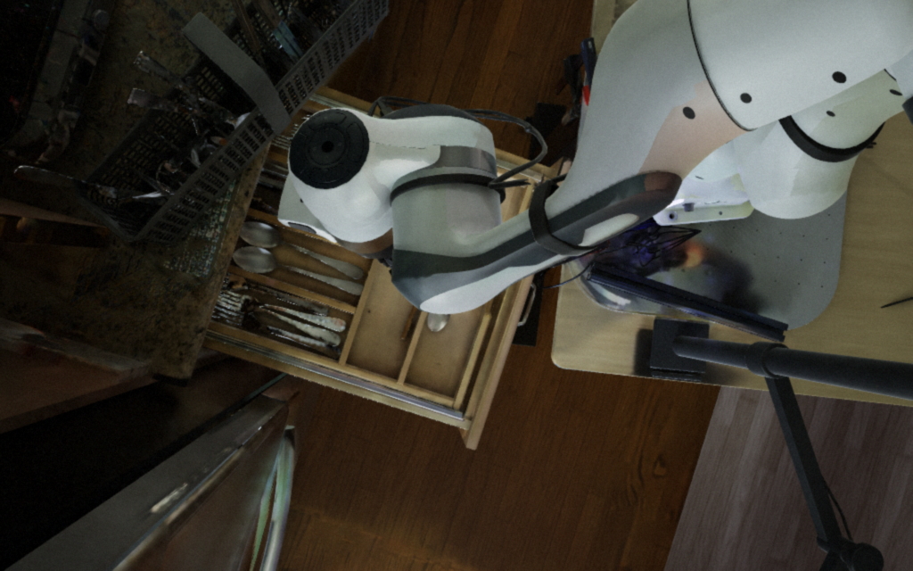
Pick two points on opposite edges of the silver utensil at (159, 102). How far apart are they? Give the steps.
Actual size ≈ 10.9 cm
Endpoints: (128, 95), (211, 116)
Size in pixels = √((211 - 128)² + (116 - 95)²) = 86 px
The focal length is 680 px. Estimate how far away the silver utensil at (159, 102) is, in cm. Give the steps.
Depth = focal length × actual size / size in pixels = 680 × 10.9 / 86 = 86.2 cm
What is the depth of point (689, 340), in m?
1.055
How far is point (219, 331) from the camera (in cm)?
104.7
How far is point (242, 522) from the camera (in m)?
1.030
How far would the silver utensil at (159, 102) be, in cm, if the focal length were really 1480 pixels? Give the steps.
Depth = focal length × actual size / size in pixels = 1480 × 10.9 / 86 = 187.6 cm
